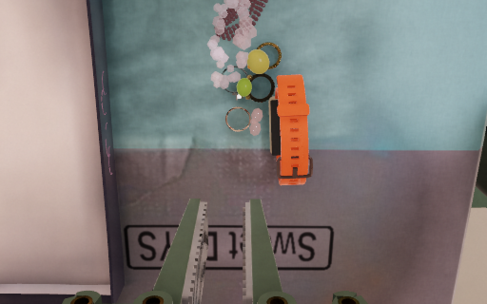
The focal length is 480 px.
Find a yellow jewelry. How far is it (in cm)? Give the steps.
Location: (261, 59)
Endpoints: (249, 69), (278, 47)
Size in the image = √((278 - 249)² + (69 - 47)²) = 36 px
Actual size ≈ 2.5 cm
Distance = focal length × actual size / size in the image = 480 × 2.5 / 36 = 33.3 cm
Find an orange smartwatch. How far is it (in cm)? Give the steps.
Location: (288, 161)
Endpoints: (285, 75), (293, 185)
Size in the image = √((293 - 285)² + (185 - 75)²) = 110 px
Actual size ≈ 7.1 cm
Distance = focal length × actual size / size in the image = 480 × 7.1 / 110 = 31.0 cm
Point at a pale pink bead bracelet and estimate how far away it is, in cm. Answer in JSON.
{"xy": [239, 41], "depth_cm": 31.6}
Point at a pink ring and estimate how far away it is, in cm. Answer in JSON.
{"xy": [253, 131], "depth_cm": 34.5}
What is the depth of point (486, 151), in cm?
41.5
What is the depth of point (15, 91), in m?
0.34
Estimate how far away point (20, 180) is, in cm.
36.2
